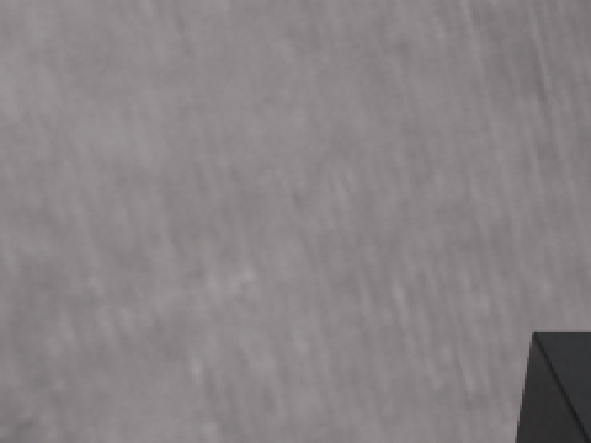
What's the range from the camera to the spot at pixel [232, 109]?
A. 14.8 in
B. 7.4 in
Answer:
B.
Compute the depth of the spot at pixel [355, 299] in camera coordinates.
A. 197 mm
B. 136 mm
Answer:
A.
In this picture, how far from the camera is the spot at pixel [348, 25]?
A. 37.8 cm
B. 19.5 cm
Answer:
B.
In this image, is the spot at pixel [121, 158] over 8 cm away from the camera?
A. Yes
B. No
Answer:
A.
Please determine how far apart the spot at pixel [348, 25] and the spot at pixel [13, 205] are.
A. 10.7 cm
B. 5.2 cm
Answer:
B.
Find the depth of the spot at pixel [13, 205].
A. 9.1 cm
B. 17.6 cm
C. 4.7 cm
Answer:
B.
